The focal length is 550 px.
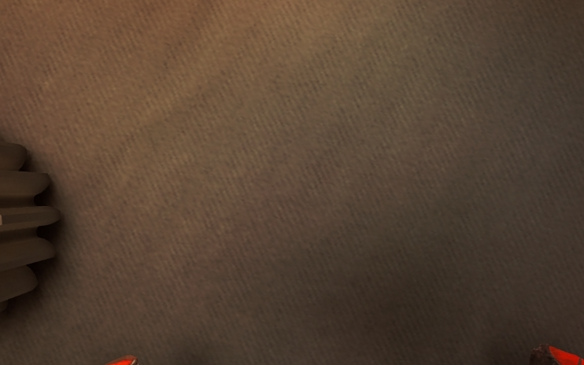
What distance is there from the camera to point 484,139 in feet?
0.400

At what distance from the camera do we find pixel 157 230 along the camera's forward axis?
0.122 metres

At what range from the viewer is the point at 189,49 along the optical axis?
0.403 feet

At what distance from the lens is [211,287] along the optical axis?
0.122m

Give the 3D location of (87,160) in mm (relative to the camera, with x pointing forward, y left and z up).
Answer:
(122, 46, 5)

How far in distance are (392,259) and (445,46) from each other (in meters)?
0.049

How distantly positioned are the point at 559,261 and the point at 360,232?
44 millimetres

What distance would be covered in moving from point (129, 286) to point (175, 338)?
0.051 feet

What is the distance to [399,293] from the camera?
0.121 metres

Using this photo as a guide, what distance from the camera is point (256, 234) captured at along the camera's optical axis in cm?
12.2

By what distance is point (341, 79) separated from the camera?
0.122 metres

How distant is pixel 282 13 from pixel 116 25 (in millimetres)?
38

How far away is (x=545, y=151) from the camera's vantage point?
122 mm

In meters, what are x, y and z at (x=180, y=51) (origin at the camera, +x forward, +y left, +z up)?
(0.123, 0.025, 0.030)

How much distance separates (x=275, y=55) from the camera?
0.123 metres

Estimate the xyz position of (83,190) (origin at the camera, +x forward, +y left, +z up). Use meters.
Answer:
(0.122, 0.047, -0.002)

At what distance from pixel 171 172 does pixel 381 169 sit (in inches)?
1.85
